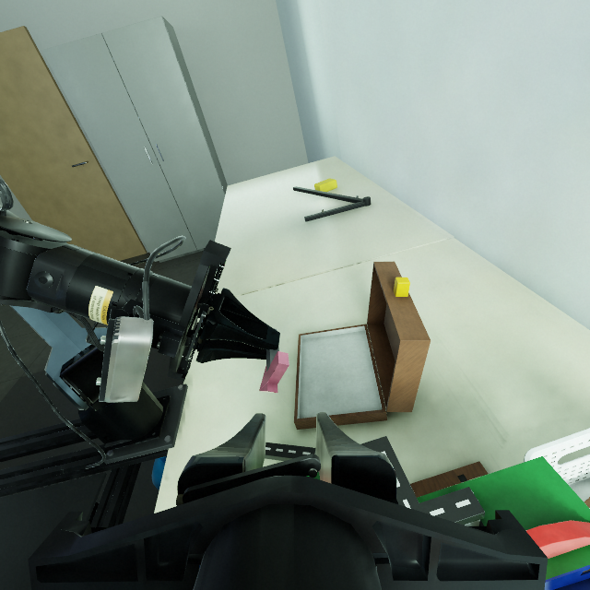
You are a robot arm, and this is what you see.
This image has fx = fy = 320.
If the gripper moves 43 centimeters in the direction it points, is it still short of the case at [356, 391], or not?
No.

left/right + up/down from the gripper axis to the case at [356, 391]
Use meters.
Aligning the claw with the case at [356, 391] in gripper coordinates takes 0.101 meters to the right and 0.114 meters down.

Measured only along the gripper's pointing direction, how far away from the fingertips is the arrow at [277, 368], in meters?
About 0.088 meters, forward only.

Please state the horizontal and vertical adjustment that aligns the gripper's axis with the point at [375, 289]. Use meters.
In the gripper's own frame, pointing the fingers straight at the point at [375, 289] calls for a shift of 0.147 meters to the right and 0.041 meters up.

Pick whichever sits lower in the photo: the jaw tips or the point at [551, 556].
The point at [551, 556] is lower in the photo.

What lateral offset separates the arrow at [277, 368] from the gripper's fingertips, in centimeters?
Roughly 1.2 centimeters to the left for the arrow at [277, 368].

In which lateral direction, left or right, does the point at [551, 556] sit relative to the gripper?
That's right.

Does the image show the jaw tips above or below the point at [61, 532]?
In the image, the jaw tips are above the point at [61, 532].

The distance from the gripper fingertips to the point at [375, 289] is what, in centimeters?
approx 42.1 centimeters

